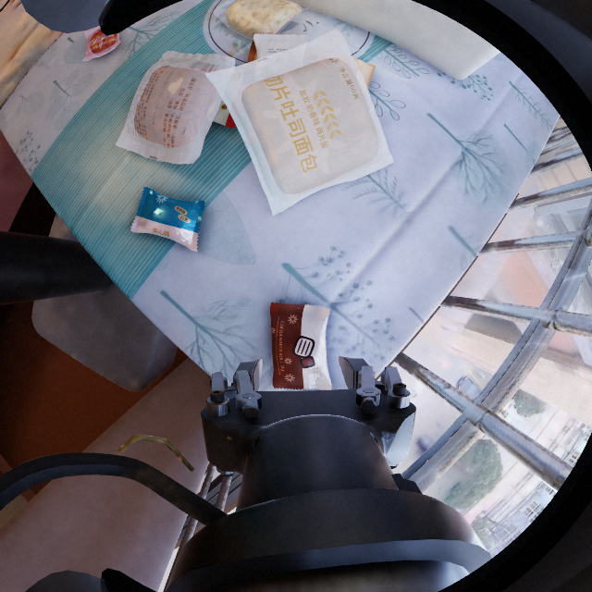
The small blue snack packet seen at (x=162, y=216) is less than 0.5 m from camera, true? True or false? true
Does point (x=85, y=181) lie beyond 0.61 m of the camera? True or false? false
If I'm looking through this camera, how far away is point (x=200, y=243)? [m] 0.262 m
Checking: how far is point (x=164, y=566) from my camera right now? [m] 0.214 m
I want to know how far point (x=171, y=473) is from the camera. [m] 0.368 m
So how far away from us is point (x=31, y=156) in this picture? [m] 0.245 m
